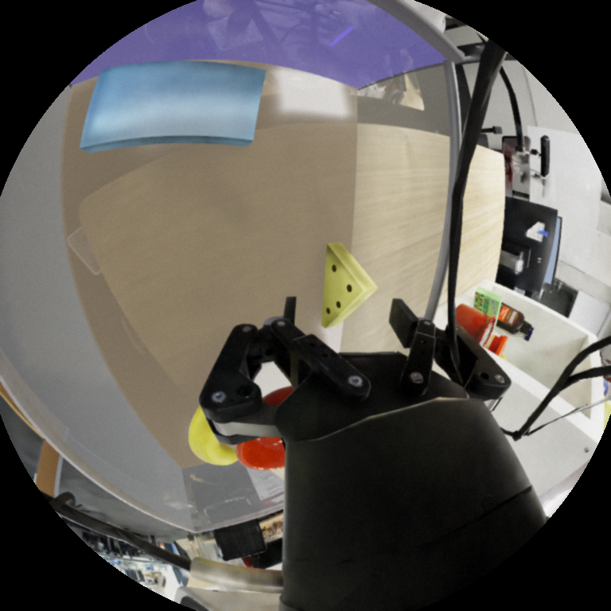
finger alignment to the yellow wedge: Right: 10 millimeters, up: 3 millimeters.
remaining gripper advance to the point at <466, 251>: 242 millimeters.
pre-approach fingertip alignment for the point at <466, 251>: Right: 323 millimeters, up: 11 millimeters.
